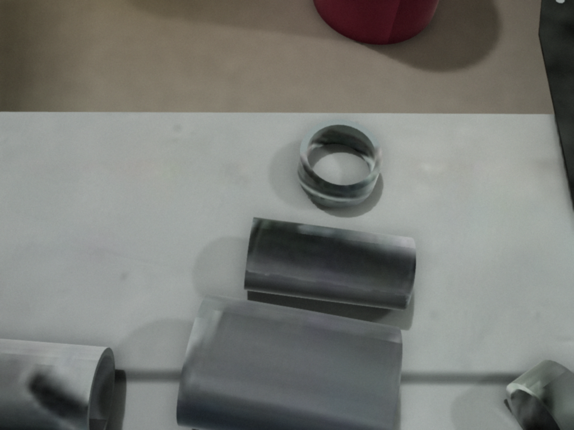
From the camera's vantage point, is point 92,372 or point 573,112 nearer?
point 92,372

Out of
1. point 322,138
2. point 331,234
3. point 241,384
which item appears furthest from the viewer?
point 322,138

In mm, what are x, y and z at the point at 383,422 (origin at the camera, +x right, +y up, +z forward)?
(23, -50, 160)

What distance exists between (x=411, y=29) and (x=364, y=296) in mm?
468

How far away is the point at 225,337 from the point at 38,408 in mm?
49

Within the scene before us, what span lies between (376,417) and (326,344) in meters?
0.02

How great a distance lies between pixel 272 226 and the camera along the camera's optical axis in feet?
0.63

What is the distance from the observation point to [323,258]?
188 millimetres

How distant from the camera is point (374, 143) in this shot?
0.707 feet

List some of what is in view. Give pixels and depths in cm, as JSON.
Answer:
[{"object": "short grey pipe", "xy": [311, 268], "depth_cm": 18.8}, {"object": "grey ring", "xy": [374, 153], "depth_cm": 21.6}]

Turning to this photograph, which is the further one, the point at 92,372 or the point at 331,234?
the point at 331,234

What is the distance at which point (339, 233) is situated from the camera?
19.3 centimetres

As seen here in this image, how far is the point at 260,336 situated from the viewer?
0.16m

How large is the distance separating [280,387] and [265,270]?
0.127 ft

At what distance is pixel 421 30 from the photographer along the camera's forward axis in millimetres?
623

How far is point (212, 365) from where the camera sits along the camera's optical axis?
6.31 inches

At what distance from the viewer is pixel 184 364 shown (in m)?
0.16

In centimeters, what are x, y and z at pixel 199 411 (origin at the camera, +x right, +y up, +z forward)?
(-2.1, -4.8, 16.2)
